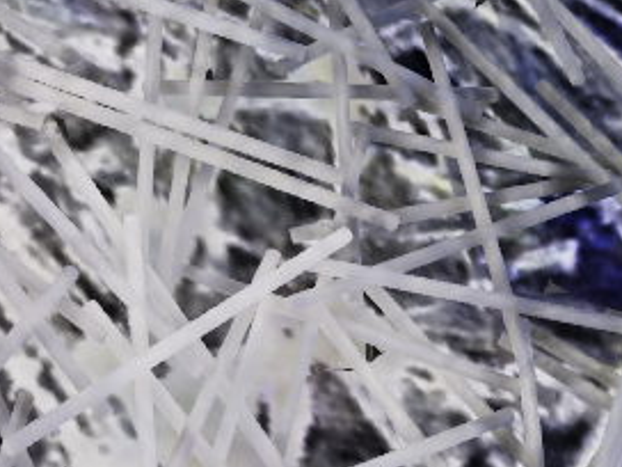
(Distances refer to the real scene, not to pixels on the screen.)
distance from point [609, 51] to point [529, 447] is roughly 0.152 m
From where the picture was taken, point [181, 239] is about 0.598 m away.
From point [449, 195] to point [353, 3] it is 0.064 m.
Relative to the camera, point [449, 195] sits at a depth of 0.659 m.
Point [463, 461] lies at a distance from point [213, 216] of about 0.095 m.
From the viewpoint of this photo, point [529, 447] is 0.606 m away.
